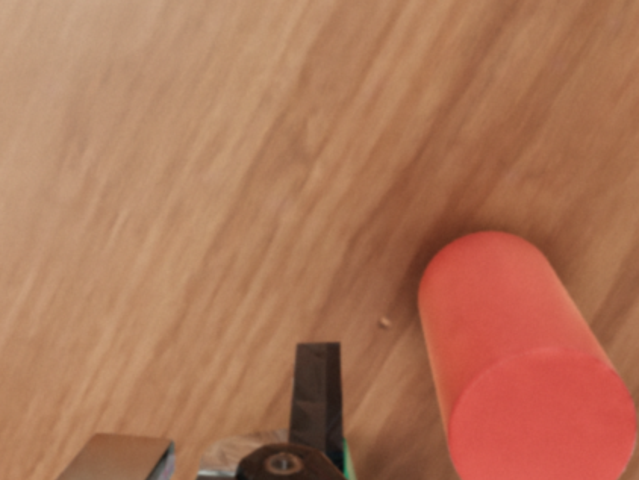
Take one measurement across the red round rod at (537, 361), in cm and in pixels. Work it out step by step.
True size ≈ 3.0 cm
Edges: (442, 421), (590, 329)
Size in pixels = sqrt((590 - 442)^2 + (421 - 329)^2) = 174 px
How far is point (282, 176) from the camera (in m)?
0.21
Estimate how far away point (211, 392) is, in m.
0.22
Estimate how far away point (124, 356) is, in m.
0.22
